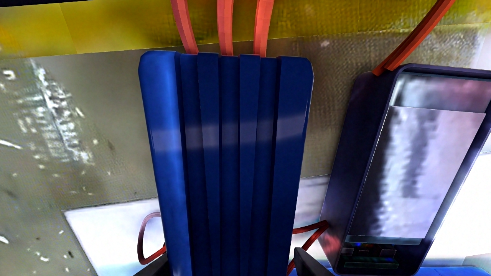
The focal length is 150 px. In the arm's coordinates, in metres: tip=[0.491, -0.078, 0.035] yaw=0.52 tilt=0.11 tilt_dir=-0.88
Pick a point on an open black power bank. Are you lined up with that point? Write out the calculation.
Open black power bank: at (393, 226)
Where the gripper would land: (240, 235)
Error right in the picture ≈ 0.107 m
Error up in the picture ≈ 0.006 m
Picture right, in the arm's axes = (cos(yaw), sin(yaw)) = (cos(0.52), sin(0.52)) = (0.868, 0.497)
Picture up, in the arm's axes = (-sin(yaw), cos(yaw)) = (-0.497, 0.868)
Move = error right × picture right + error up × picture up = 0.107 × (0.868, 0.497) + 0.006 × (-0.497, 0.868) = (0.090, 0.058) m
Goal = tip + move = (0.491, -0.078) + (0.090, 0.058) = (0.581, -0.020) m
Length of the move = √(0.090² + 0.058²) = 0.107 m
Lined up (within 0.02 m)? 0.107 ≥ 0.02, so no
